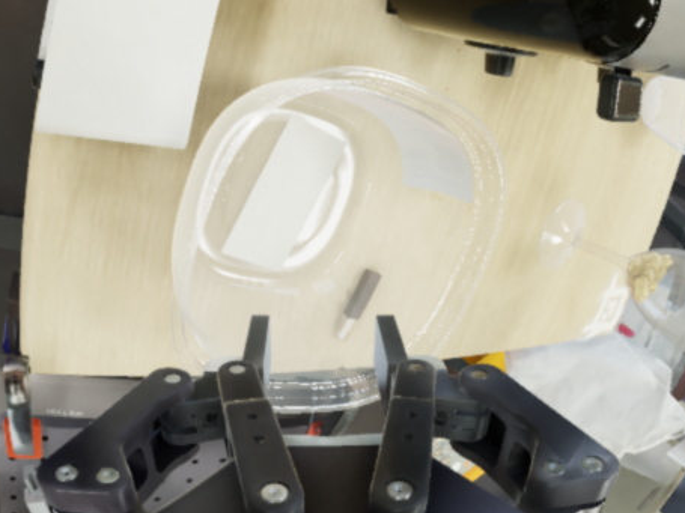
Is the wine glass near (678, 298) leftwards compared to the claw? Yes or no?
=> no
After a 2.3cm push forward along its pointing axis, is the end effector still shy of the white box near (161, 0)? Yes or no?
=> yes
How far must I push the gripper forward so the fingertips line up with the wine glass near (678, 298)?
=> 14.4cm
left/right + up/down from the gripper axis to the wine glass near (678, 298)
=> right by 29.7cm, down by 6.2cm
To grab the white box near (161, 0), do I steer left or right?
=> left
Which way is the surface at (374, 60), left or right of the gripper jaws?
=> right
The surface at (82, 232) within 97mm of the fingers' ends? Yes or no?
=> no
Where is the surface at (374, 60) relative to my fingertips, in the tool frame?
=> right by 4.0cm, up by 10.9cm, forward by 17.8cm
